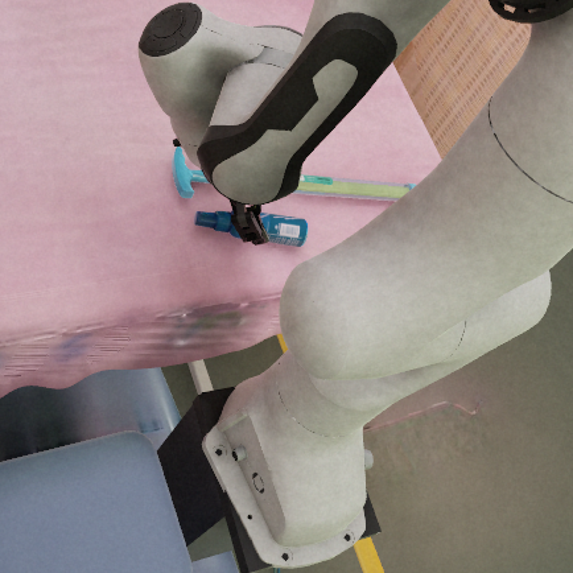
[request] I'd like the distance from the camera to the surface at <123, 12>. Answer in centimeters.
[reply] 118.6
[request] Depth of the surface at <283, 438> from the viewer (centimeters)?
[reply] 80.2
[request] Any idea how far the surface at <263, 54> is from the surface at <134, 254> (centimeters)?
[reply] 34.6
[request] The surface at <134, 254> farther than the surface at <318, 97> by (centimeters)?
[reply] 35.6
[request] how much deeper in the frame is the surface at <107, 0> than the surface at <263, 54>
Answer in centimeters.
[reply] 44.0
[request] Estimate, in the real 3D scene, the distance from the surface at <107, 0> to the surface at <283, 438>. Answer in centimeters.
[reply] 74.8
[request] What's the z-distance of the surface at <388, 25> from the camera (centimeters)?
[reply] 58.4
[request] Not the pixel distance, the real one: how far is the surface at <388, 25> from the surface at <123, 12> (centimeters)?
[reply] 71.6
